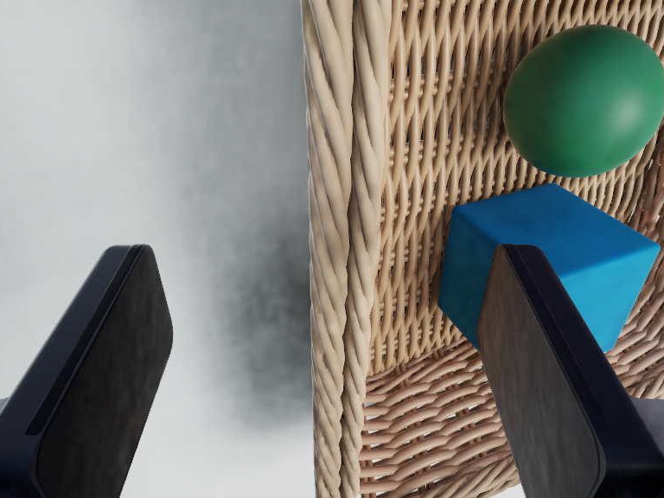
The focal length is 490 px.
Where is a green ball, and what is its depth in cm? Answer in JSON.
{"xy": [560, 104], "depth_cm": 13.2}
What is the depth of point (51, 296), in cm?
14.7
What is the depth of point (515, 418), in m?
0.07
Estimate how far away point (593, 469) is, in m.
0.05
